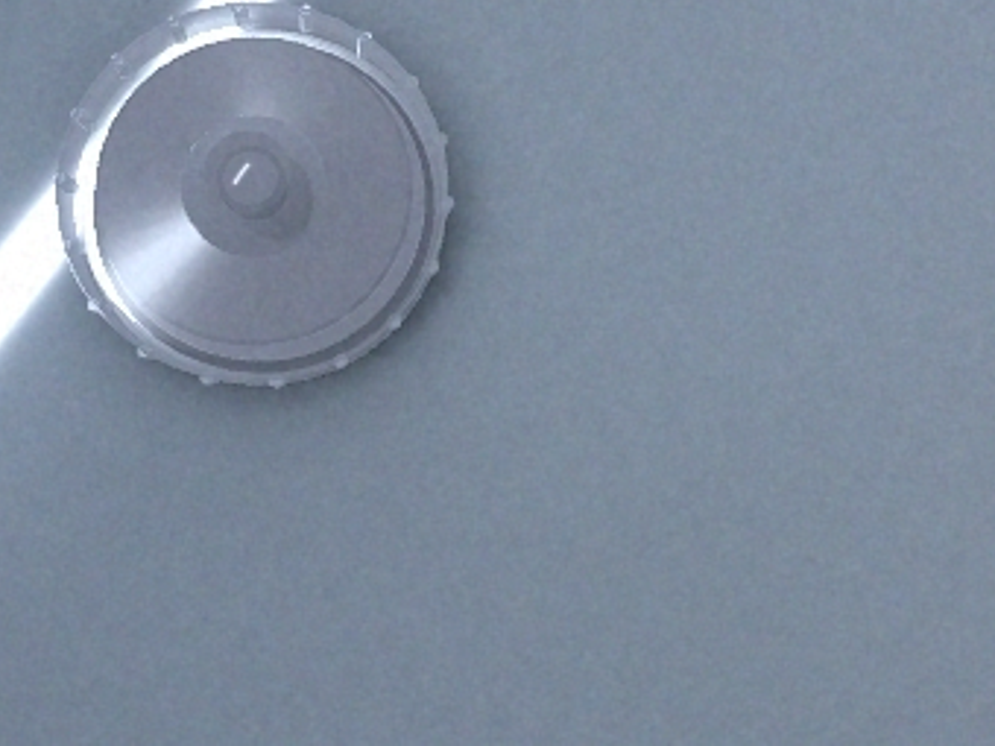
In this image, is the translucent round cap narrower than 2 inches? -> yes
